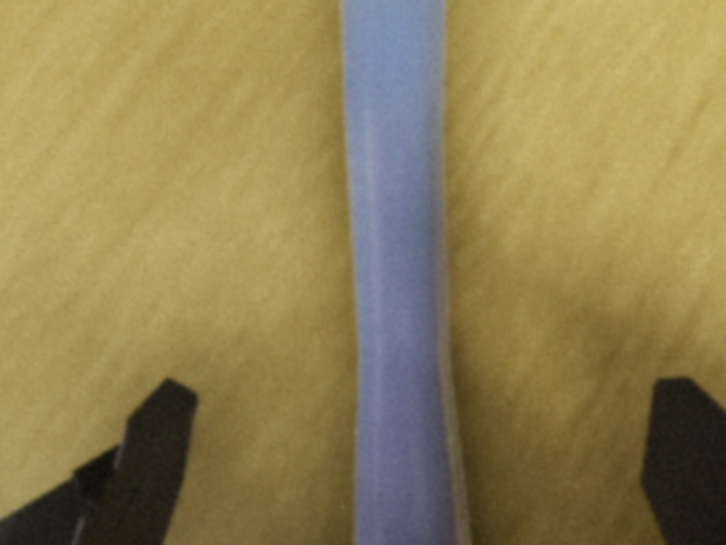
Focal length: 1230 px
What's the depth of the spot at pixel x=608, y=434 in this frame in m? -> Roughly 0.160 meters
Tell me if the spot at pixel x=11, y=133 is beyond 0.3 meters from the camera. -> No
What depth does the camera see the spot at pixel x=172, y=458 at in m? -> Roughly 0.110 meters
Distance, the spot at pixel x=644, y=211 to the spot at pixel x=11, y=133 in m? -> Roughly 0.085 meters
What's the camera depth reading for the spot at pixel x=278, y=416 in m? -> Roughly 0.157 meters
